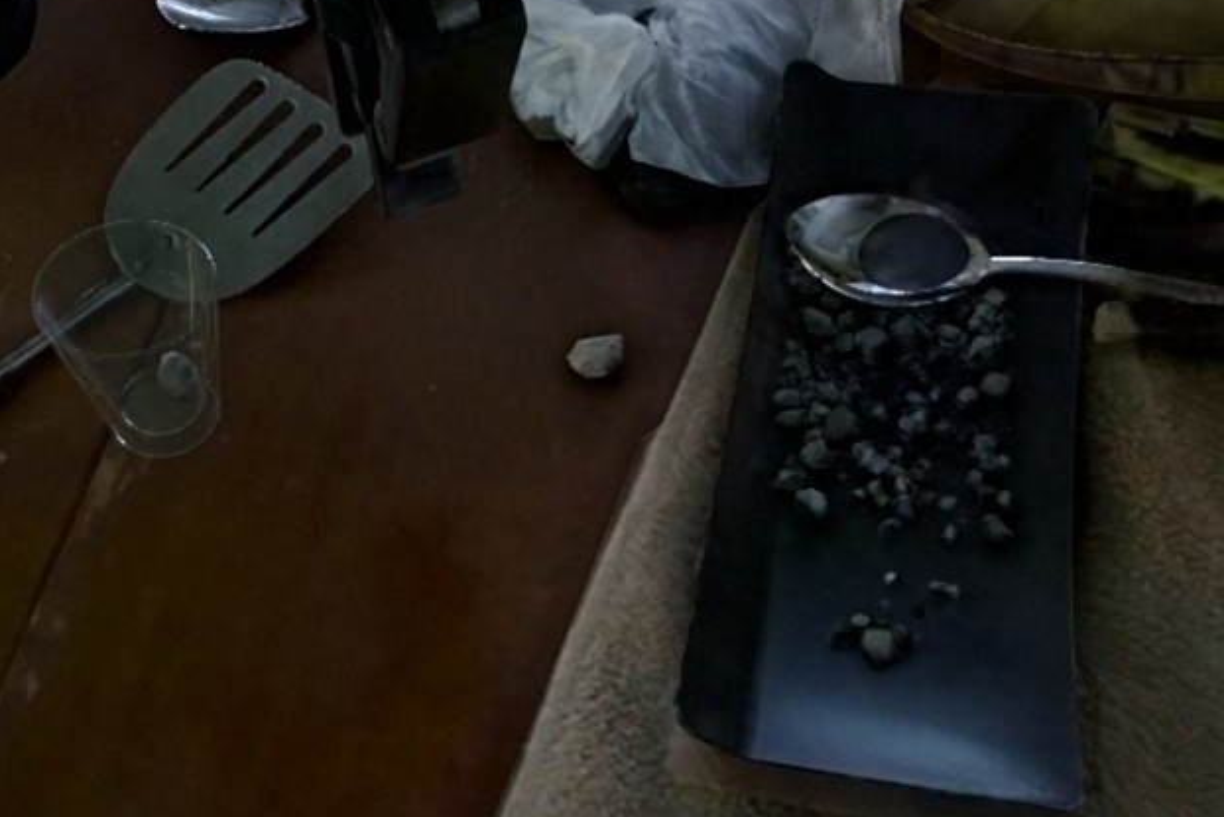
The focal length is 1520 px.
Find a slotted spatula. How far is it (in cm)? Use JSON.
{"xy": [138, 191], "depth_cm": 52.4}
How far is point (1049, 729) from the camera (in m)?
0.389
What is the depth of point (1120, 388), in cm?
48.2
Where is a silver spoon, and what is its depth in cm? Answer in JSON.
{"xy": [185, 8], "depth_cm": 58.3}
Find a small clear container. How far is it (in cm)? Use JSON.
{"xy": [156, 302], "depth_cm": 47.5}
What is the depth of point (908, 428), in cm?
46.5
